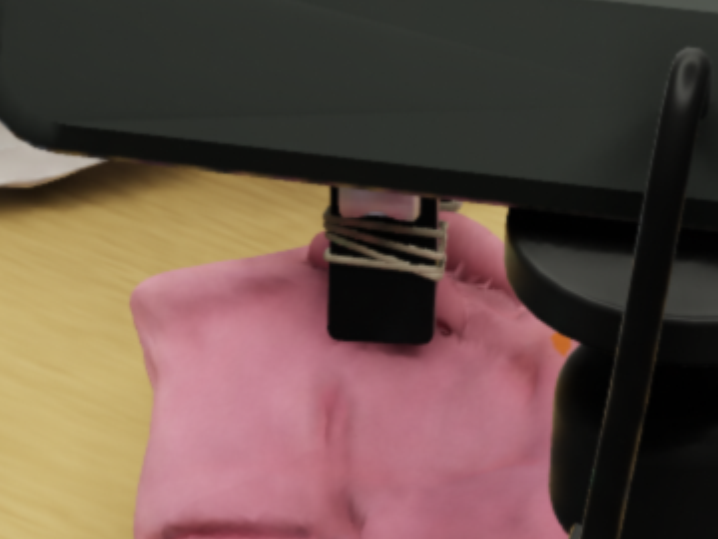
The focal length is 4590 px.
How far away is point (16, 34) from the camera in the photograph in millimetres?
554

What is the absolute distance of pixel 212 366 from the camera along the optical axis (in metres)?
0.943

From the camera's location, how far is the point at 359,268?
93.1 centimetres

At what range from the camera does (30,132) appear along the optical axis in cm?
55.6

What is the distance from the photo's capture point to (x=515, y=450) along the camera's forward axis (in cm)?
91.3

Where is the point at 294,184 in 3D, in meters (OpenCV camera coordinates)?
(-0.015, -0.020, 1.089)

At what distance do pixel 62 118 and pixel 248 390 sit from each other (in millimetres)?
382

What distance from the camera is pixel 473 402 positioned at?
92.6cm

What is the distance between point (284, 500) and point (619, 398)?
38.7cm

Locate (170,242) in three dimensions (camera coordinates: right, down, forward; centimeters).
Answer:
(-4.4, -0.6, 106.5)

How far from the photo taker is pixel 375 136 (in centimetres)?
54.8

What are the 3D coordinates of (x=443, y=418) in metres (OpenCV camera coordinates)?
(0.017, 0.030, 0.924)

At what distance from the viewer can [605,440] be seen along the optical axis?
0.533 metres

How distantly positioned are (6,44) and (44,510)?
425mm

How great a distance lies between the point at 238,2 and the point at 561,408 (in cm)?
6.5

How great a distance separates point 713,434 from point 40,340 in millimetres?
483

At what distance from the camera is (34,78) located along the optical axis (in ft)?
1.816
